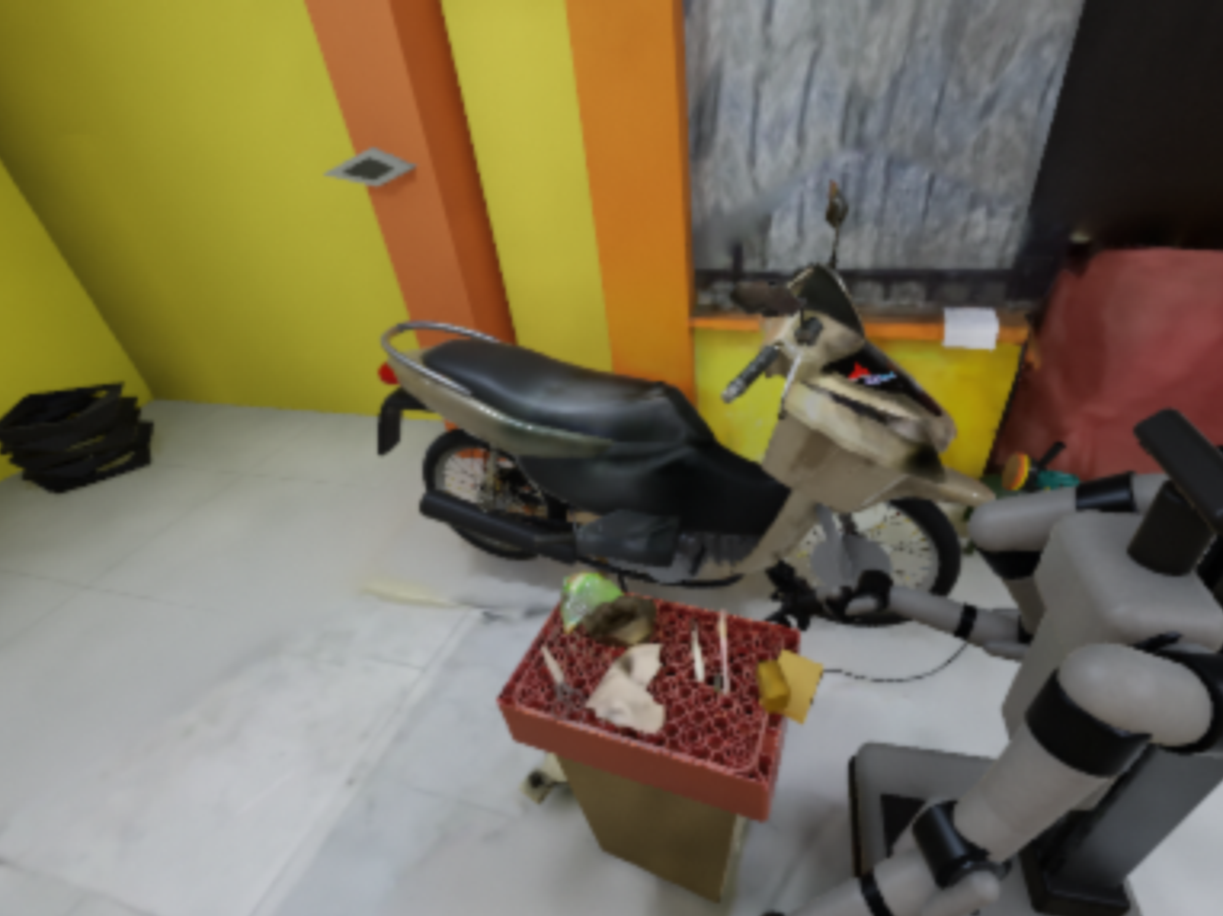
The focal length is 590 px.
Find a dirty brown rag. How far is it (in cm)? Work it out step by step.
Pixel: (635, 629)
Opposite edges: (582, 622), (656, 622)
Size in pixels = 656 - 582 = 74 px
True size ~ 14.1 cm
Distance = focal length * true size / size in pixels = 590 * 14.1 / 74 = 112.4 cm
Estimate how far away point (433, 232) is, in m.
2.211
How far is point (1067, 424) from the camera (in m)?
2.105
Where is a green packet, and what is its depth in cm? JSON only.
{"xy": [606, 590], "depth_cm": 115.0}
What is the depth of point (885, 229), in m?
1.898
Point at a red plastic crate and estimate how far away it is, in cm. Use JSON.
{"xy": [718, 735], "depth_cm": 91.9}
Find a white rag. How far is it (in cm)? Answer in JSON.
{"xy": [625, 699], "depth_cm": 95.5}
